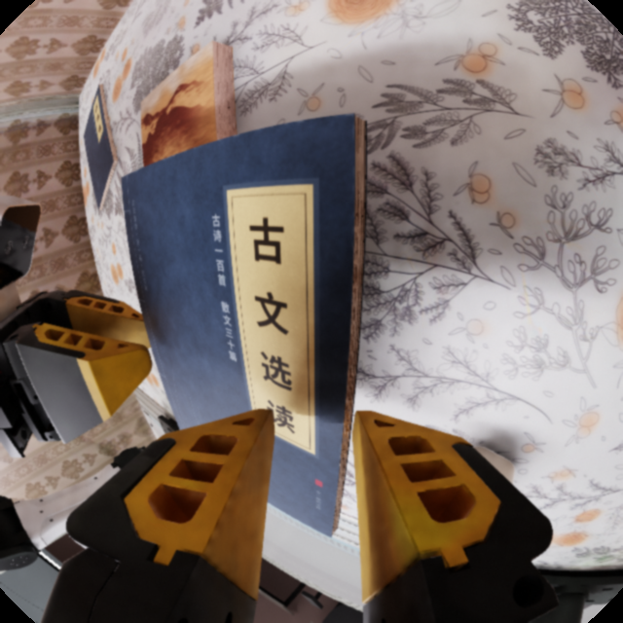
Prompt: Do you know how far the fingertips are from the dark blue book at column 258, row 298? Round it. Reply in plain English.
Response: Approximately 2 inches.

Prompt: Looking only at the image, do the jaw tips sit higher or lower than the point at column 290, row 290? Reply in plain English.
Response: In the image, the jaw tips appear lower than the point at column 290, row 290.

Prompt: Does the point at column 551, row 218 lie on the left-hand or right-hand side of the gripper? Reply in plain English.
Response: Hmm, right.

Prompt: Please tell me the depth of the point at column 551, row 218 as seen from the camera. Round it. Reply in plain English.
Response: It's about 4 inches away.

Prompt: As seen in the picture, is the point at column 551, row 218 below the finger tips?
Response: No.

